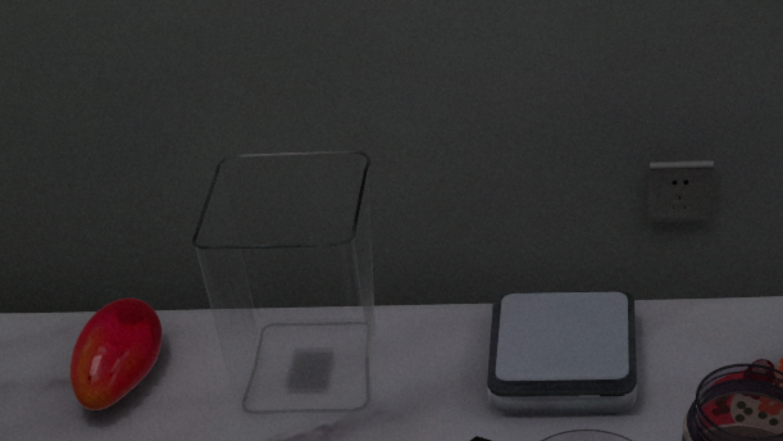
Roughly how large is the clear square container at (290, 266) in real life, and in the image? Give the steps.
Actual size ≈ 21.3 cm
Edges: (279, 154), (288, 417)
Size in the image = √((288 - 279)² + (417 - 154)²) = 263 px
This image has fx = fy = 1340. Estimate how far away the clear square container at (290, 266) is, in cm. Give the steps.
Distance = focal length × actual size / size in the image = 1340 × 21.3 / 263 = 108.5 cm
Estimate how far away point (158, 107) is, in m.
2.00
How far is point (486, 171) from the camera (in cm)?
204.0
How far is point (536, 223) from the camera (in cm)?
209.9
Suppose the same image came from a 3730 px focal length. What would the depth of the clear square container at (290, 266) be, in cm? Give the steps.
Distance = focal length × actual size / size in the image = 3730 × 21.3 / 263 = 302.1 cm
